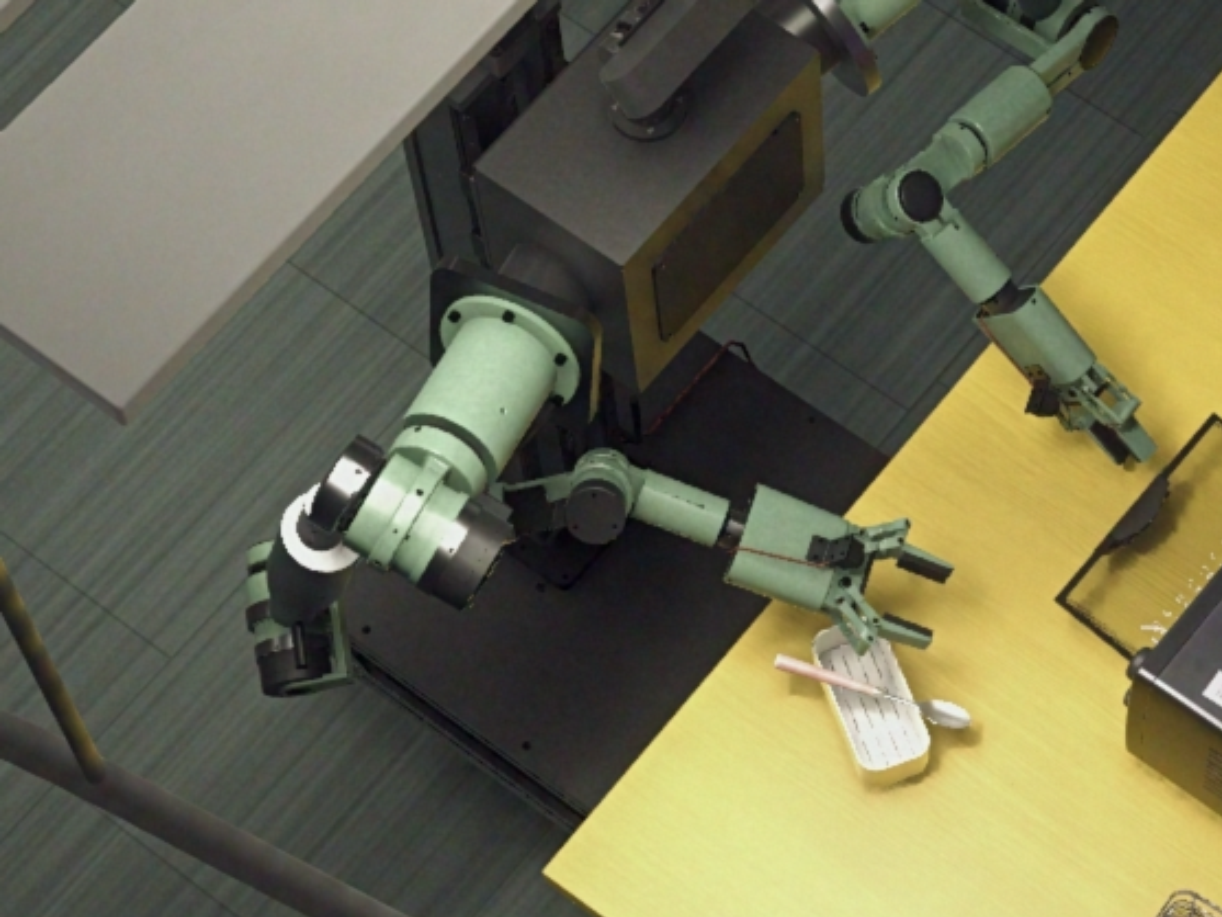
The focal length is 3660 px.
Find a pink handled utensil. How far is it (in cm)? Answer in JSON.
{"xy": [937, 711], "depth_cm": 347.1}
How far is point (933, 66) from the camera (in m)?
4.751
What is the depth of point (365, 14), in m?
2.006
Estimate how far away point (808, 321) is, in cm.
458.3
